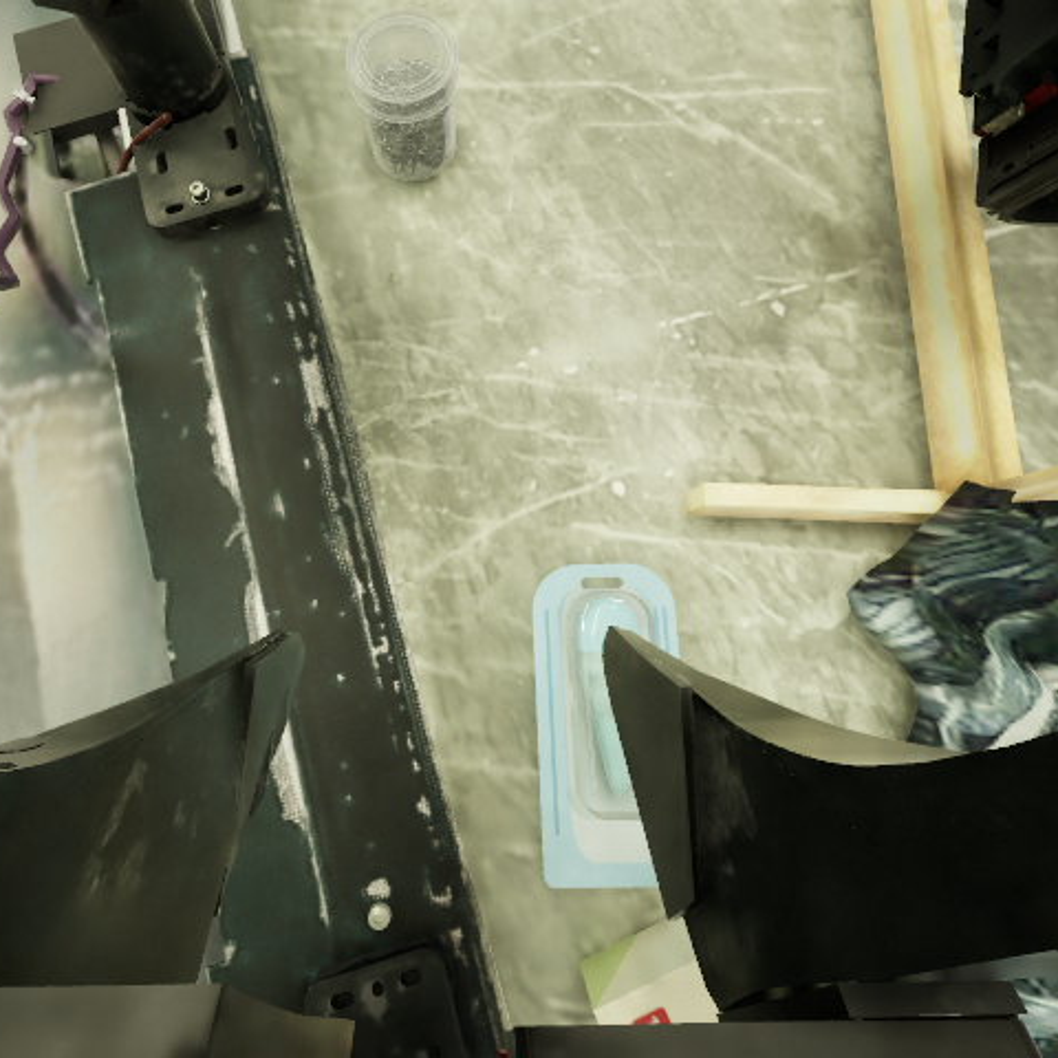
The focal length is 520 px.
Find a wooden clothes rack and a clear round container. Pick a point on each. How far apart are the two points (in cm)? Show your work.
Wooden clothes rack: pixel (957, 413), depth ≈ 25.3 cm
Clear round container: pixel (393, 155), depth ≈ 30.5 cm
Gap in the image plane ≈ 32.3 cm
Depth gap = 30.5 - 25.3 = 5.2 cm
Straight-line distance = √(gap in the image plane² + depth gap²) = √(32.3² + 5.2²) = 32.7 cm
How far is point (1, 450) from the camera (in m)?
0.303
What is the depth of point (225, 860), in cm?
11.2
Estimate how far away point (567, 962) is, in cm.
25.0
